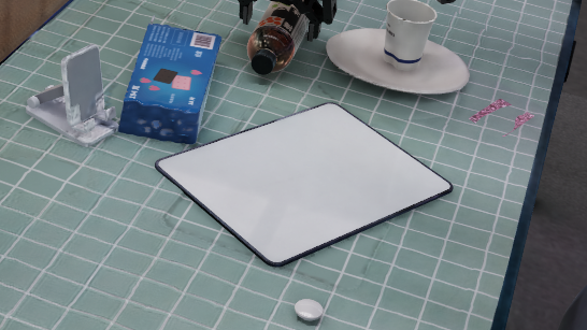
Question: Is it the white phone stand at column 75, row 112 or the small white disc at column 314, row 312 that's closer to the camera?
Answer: the small white disc

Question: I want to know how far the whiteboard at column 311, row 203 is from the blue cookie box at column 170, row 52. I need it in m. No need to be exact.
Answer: 0.3 metres

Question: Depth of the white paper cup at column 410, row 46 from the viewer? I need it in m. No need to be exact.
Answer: 1.7 metres

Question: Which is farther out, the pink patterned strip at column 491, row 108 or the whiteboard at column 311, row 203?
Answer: the pink patterned strip

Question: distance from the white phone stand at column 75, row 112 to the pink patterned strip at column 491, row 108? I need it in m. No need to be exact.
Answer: 0.6 metres

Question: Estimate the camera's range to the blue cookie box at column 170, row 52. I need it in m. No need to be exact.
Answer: 1.6 metres

